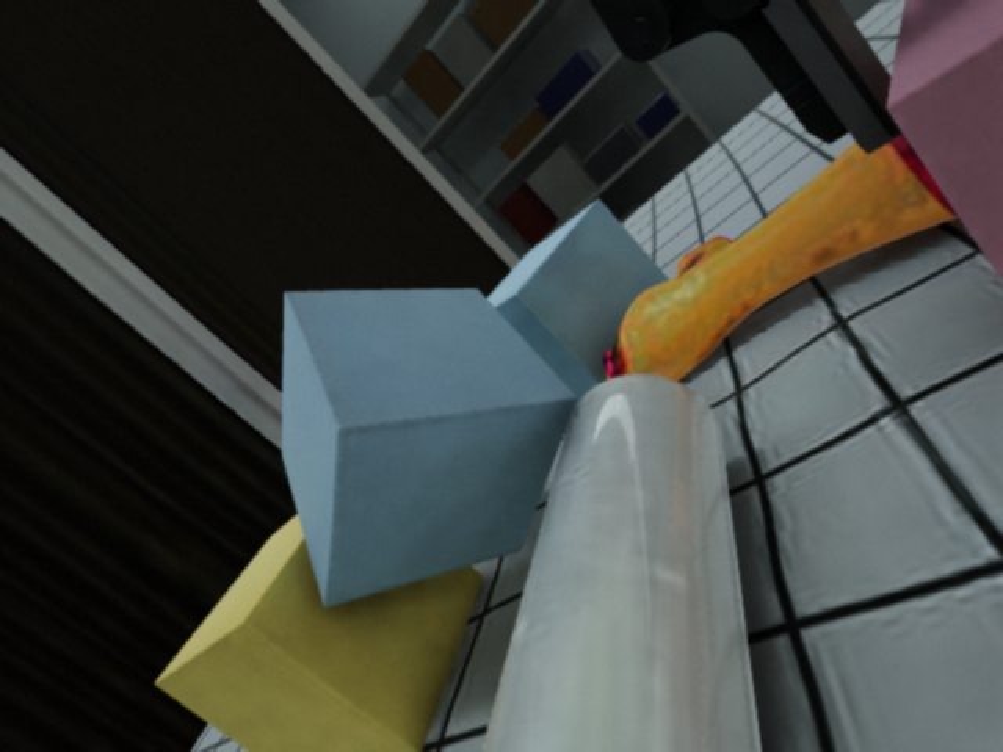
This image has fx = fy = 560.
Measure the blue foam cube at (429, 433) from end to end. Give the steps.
Real size ~ 9.7 cm
Edge pixels: (427, 289), (431, 576)
Apparent size = sqrt((431 - 427)**2 + (576 - 289)**2) = 287 px
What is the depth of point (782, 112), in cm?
43.8
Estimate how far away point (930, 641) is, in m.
0.096
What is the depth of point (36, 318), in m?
0.640
